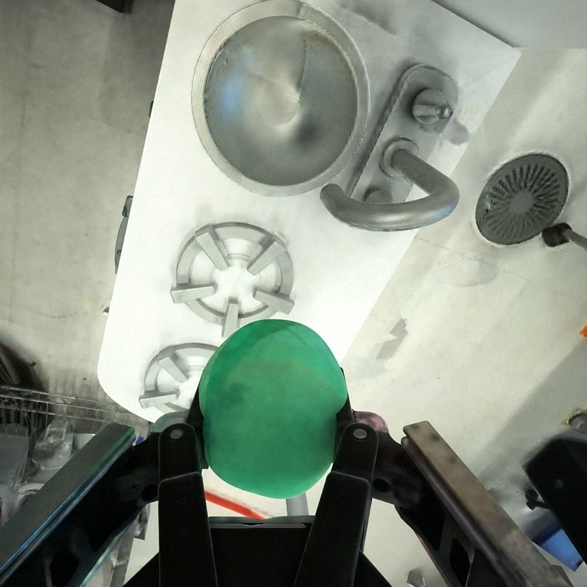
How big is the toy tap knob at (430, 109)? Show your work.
Physical span ≈ 3.0 cm
Opposite edges: (422, 91), (436, 120)
Span in the image = √((436 - 422)² + (120 - 91)²) = 32 px
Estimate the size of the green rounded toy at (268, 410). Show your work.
Physical span ≈ 6.3 cm
Opposite edges: (250, 492), (289, 320)
Span in the image = √((289 - 250)² + (492 - 320)²) = 176 px
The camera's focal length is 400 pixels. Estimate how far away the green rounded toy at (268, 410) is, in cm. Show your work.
Depth = focal length · physical span / span in the image = 400 · 6.3 / 176 = 14.3 cm
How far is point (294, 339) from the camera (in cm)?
14.5
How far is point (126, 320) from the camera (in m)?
0.47
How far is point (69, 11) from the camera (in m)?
0.67
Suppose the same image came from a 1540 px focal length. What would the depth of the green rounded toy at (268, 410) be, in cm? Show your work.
Depth = focal length · physical span / span in the image = 1540 · 6.3 / 176 = 55.1 cm
